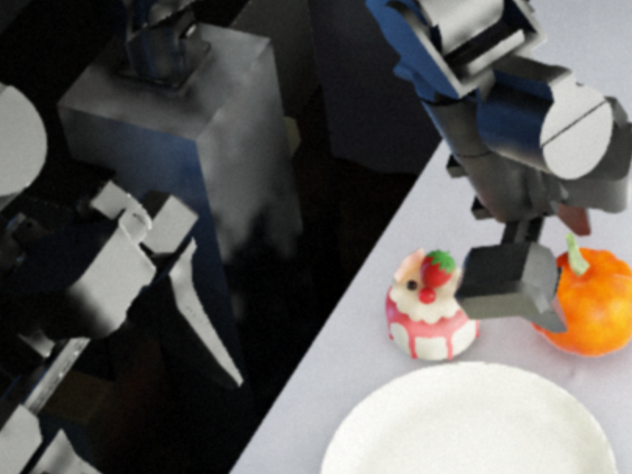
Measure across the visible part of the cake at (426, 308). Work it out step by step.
Physical span ~ 7.9 cm
Opposite edges: (408, 254), (444, 358)
Apparent span = sqrt((444 - 408)**2 + (358 - 254)**2) = 110 px
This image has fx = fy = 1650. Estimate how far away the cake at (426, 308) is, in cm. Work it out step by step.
Distance = focal length * physical span / apparent span = 1650 * 7.9 / 110 = 118.5 cm
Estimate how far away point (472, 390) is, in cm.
115.1
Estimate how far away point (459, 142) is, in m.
1.06
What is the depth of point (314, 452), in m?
1.14
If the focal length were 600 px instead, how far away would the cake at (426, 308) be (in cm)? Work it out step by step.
Distance = focal length * physical span / apparent span = 600 * 7.9 / 110 = 43.1 cm
